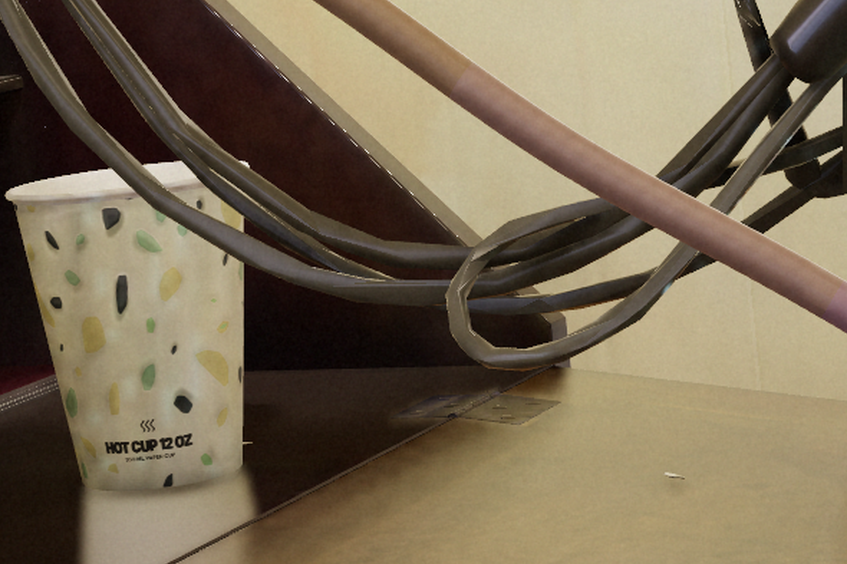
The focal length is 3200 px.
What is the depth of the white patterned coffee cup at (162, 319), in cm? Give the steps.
Actual span ≈ 7.3 cm
Edges: (50, 349), (243, 298)
Span in the image = sqrt((243 - 50)^2 + (349 - 298)^2) = 200 px
Distance from the camera = focal length * actual span / span in the image = 3200 * 7.3 / 200 = 116.8 cm
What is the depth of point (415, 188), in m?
1.354
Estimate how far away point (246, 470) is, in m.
1.177
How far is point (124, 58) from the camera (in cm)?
71.4
